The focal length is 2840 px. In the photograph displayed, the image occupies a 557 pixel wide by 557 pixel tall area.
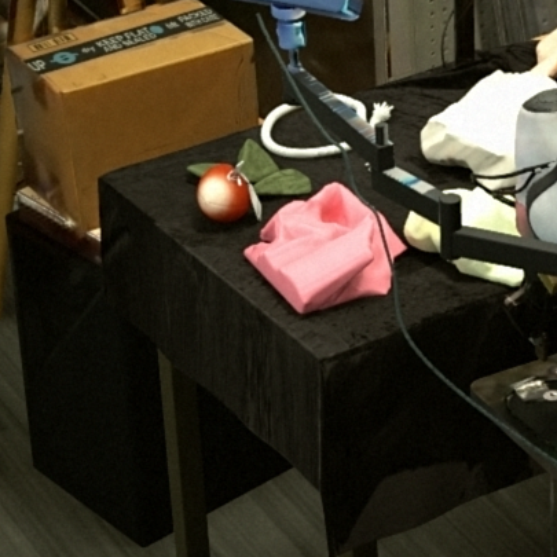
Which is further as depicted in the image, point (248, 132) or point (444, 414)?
point (248, 132)

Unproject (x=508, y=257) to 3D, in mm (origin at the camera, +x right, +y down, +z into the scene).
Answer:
(240, -22, 2964)

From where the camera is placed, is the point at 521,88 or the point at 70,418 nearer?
the point at 521,88

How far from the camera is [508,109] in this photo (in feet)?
12.770

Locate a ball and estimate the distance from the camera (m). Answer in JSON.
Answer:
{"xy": [227, 190], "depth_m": 3.777}

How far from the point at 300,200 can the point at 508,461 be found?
45.8 centimetres

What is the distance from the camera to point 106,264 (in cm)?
400.8

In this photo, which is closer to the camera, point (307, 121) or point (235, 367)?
point (235, 367)

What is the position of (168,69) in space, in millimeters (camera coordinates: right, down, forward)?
(-172, -327, 4432)

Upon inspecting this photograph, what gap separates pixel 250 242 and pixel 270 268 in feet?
0.397

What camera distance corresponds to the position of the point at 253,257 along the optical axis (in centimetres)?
371.3

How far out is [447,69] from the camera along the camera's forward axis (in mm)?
4166

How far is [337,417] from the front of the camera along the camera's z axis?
356.3cm

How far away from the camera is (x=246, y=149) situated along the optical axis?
12.822ft

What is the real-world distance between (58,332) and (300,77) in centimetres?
150.2

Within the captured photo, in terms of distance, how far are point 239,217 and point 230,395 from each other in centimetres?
24.5

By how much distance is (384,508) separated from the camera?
144.32 inches

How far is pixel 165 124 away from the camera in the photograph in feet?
14.648
